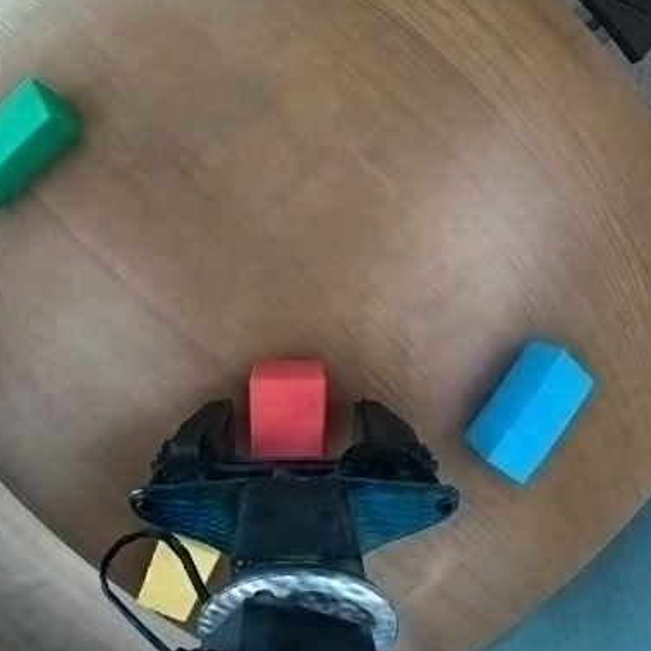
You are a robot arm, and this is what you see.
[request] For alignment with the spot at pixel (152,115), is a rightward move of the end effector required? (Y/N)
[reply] N.
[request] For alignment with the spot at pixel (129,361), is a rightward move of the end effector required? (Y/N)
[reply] N.
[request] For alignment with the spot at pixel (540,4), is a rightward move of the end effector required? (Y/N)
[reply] Y.
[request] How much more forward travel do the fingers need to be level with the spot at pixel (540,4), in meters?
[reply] Approximately 0.013 m.
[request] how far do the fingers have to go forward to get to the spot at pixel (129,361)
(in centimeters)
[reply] 1.4 cm more.
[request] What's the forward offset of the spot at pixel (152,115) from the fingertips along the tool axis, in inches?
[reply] Roughly 0.6 in ahead of the tips.
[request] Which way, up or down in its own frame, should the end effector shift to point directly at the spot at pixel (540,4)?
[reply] It's up in the gripper's frame.
